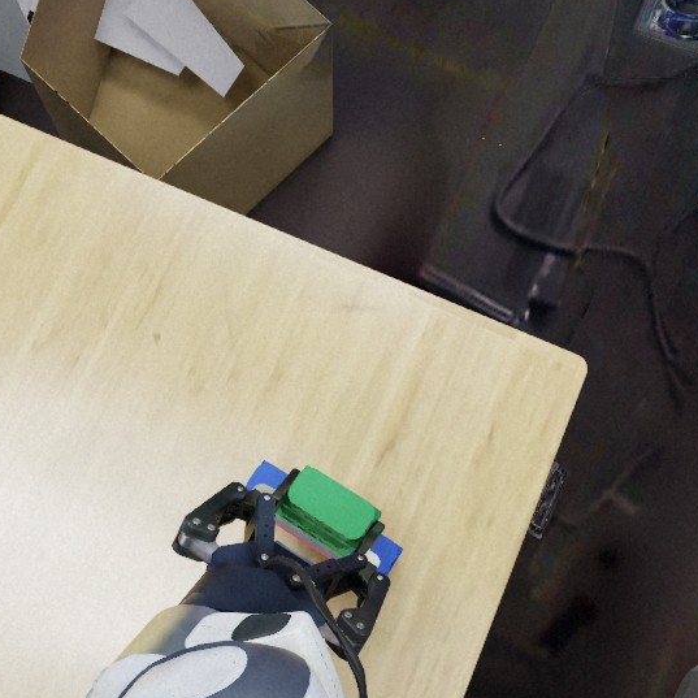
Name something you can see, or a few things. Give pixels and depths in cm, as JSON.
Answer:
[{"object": "open carton", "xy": [111, 68], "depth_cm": 202.5}, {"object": "green block", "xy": [319, 495], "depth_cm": 93.0}]

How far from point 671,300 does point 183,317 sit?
40.37 inches

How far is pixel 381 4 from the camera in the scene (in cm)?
206.0

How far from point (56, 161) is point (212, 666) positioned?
2.014 ft

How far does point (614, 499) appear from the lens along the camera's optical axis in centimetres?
189.0

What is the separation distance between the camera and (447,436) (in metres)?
1.121

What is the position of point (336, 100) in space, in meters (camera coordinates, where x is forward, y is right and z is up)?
(2.022, -0.020, 0.381)

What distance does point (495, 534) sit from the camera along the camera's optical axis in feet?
3.618

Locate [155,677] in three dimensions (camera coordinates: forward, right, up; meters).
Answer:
(0.693, -0.094, -0.161)

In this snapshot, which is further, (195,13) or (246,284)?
(195,13)

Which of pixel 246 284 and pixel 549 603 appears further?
pixel 549 603

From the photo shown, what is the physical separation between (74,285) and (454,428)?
0.339 metres

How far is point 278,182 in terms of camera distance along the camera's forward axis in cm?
198.6

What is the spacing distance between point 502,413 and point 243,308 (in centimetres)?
23.7

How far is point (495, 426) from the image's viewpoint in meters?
1.122

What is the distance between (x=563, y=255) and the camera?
1971mm

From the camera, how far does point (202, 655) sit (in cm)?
69.2
